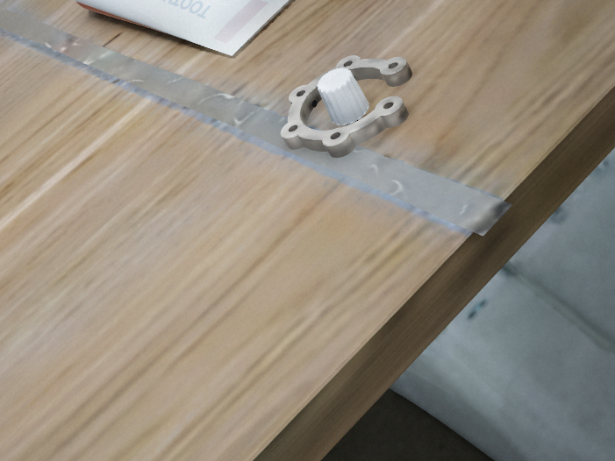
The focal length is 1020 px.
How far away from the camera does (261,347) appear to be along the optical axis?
1.136 feet

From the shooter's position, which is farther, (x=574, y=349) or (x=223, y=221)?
(x=574, y=349)

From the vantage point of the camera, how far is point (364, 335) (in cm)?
33.1

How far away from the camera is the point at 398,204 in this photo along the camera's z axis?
0.370 meters

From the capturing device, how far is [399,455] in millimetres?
1384

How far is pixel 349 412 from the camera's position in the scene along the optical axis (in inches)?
13.17

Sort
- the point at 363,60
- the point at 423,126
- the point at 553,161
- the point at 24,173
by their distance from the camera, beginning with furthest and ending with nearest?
the point at 24,173 → the point at 363,60 → the point at 423,126 → the point at 553,161

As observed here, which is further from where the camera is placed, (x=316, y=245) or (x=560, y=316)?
(x=560, y=316)

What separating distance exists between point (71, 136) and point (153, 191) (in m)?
0.092

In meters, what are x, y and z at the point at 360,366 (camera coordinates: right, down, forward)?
(0.017, 0.044, 0.331)

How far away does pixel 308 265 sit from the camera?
1.202 ft

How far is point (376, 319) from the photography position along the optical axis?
0.334 meters

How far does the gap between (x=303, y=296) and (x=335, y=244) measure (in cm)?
2.5

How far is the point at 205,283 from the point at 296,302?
4.5 centimetres

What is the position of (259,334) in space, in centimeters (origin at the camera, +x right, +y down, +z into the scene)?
(-1.7, 3.6, 35.1)

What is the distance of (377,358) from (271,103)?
161 millimetres

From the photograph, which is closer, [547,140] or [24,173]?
[547,140]

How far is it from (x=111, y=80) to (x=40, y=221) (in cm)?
10.7

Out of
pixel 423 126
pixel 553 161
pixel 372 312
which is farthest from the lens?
pixel 423 126

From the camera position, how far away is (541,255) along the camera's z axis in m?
1.299

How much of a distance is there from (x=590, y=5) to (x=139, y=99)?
0.224 meters

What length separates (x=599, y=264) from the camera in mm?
1296

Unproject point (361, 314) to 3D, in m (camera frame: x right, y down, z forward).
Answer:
(0.018, 0.028, 0.338)
